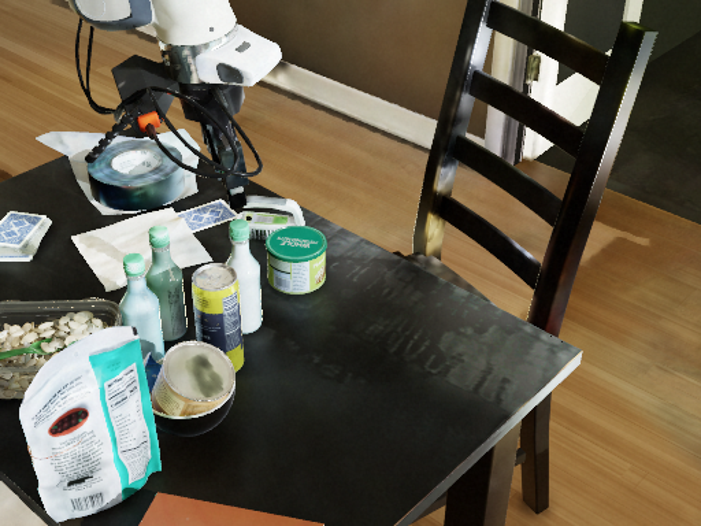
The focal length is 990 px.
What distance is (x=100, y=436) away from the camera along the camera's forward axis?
41.20 inches

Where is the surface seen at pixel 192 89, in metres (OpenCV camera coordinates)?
(-0.176, -0.193, 1.099)

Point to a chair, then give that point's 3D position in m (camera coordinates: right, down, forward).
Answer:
[577,143], at (0.372, -0.197, 1.620)

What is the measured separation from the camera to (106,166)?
160.3 centimetres

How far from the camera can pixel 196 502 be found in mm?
1041

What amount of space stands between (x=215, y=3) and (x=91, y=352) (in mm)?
389

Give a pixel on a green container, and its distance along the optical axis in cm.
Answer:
(285, 241), 141.1 cm

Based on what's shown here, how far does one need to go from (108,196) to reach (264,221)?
264 mm

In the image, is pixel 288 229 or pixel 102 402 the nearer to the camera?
pixel 102 402

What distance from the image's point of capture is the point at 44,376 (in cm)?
98.9

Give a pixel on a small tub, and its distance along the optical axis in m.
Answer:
(164, 400), 1.128 m

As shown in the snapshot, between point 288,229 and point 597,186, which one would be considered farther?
point 597,186

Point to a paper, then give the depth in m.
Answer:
(73, 141), 1.735 m

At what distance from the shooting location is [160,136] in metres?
1.738

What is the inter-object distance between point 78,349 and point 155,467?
0.201 meters

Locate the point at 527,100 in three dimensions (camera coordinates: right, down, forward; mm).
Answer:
(308, -281, 1709)

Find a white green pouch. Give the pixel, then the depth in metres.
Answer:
[110,467], 1.069 metres

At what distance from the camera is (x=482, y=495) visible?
142.7 cm

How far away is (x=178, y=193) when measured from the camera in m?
1.619

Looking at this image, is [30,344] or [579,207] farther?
[579,207]

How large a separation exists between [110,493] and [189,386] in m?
0.144

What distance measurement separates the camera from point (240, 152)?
1119mm
